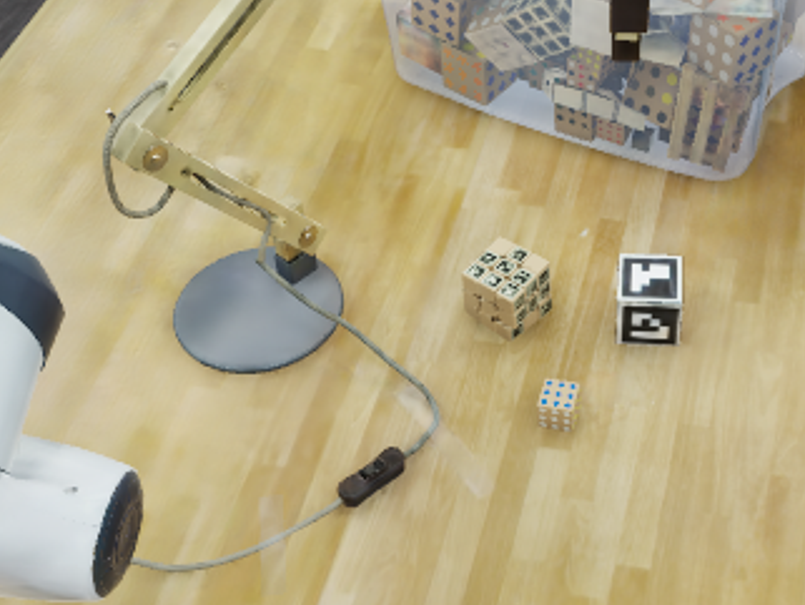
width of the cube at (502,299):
3.3 inches
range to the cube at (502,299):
42.6 inches
